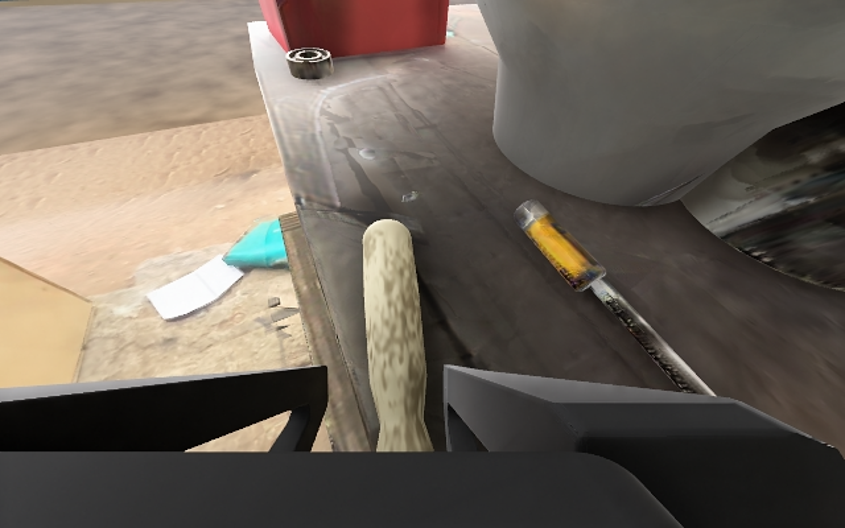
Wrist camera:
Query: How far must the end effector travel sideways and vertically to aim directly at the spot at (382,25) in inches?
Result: 1 inch to the left / 12 inches up.
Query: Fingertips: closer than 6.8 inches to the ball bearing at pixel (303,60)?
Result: No.
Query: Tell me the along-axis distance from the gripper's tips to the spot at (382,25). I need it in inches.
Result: ~8 inches.
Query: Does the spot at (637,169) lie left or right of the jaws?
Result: Right.
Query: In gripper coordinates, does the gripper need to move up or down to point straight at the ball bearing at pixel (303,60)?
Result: Shift up.
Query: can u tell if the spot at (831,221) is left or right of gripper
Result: Right.
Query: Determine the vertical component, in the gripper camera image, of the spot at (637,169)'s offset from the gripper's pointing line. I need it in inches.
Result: 4 inches up.
